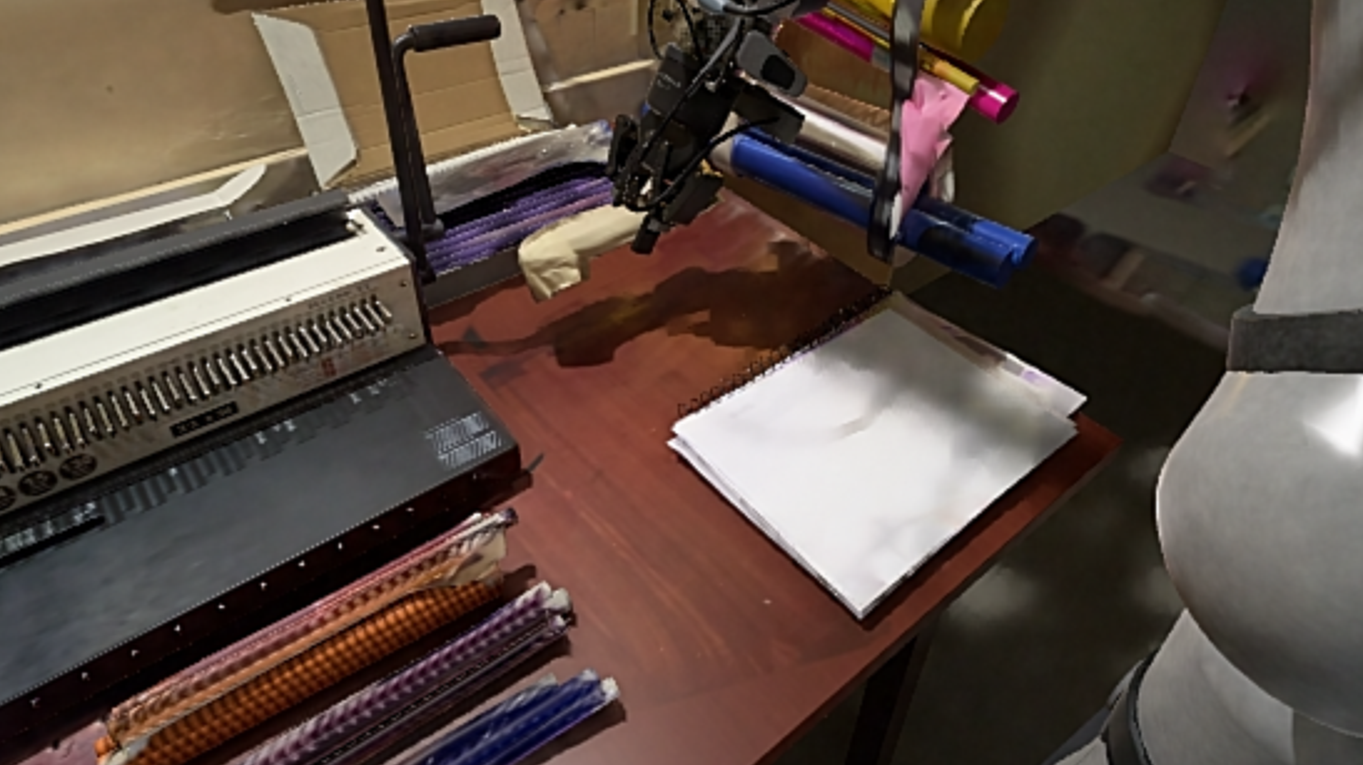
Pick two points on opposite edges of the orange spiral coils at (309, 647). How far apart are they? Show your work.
Actual size ≈ 5.1 cm
Endpoints: (291, 613), (330, 685)
Size in pixels = √((330 − 291)² + (685 − 613)²) = 82 px
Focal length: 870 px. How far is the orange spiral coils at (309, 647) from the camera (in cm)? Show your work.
Distance from the camera = focal length × actual size ÷ size in pixels = 870 × 5.1 ÷ 82 = 54.1 cm
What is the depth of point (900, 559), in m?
0.625
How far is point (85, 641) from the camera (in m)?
0.523
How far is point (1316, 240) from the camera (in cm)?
26.2
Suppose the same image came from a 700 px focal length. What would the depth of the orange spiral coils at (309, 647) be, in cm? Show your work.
Distance from the camera = focal length × actual size ÷ size in pixels = 700 × 5.1 ÷ 82 = 43.5 cm
